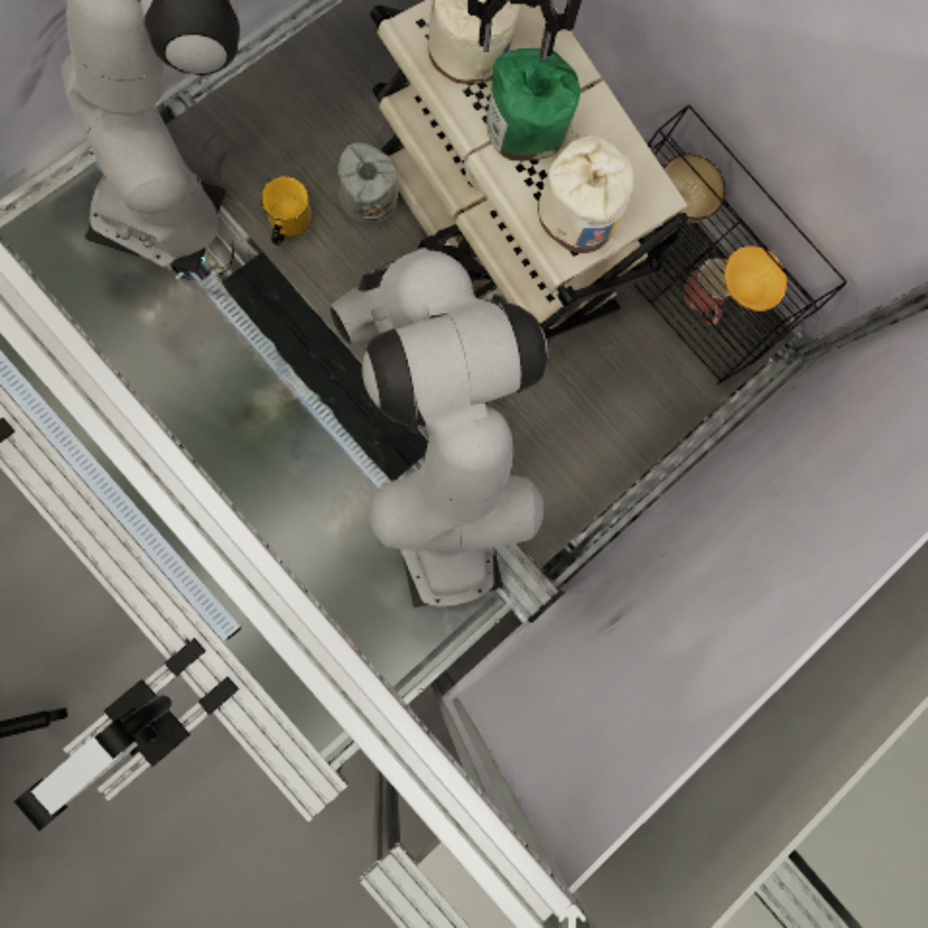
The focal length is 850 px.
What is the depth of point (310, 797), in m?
1.512
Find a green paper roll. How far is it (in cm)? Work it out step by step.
Pixel: (517, 91)
Edges: (489, 104), (577, 104)
Apparent size = 577 - 489 = 88 px
Physical size ≈ 12.3 cm
Depth = focal length · physical size / apparent size = 850 · 12.3 / 88 = 118.8 cm
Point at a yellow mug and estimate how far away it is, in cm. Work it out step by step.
Pixel: (285, 196)
Edges: (278, 176), (294, 235)
Apparent size = √((294 - 278)² + (235 - 176)²) = 61 px
Physical size ≈ 10.8 cm
Depth = focal length · physical size / apparent size = 850 · 10.8 / 61 = 150.5 cm
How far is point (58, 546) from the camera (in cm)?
220.3
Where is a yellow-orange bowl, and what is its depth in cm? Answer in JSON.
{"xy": [751, 290], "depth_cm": 159.5}
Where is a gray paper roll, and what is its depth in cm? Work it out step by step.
Pixel: (376, 174)
Edges: (368, 145), (368, 223)
Apparent size = 223 - 145 = 78 px
Physical size ≈ 14.2 cm
Depth = focal length · physical size / apparent size = 850 · 14.2 / 78 = 154.7 cm
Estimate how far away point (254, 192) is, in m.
1.623
